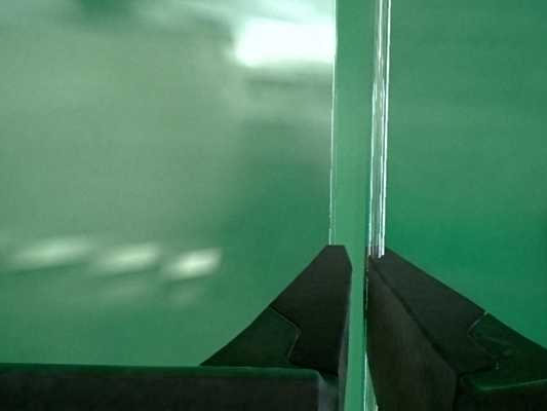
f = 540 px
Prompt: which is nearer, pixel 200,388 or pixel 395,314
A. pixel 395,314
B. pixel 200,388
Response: B

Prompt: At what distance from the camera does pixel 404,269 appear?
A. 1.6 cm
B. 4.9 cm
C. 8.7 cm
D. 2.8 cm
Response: C

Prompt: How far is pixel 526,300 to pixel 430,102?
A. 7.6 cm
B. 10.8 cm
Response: A

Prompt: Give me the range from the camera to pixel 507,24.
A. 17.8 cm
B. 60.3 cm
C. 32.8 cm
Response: A

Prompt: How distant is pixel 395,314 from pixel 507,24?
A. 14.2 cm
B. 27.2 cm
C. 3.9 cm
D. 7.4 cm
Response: A

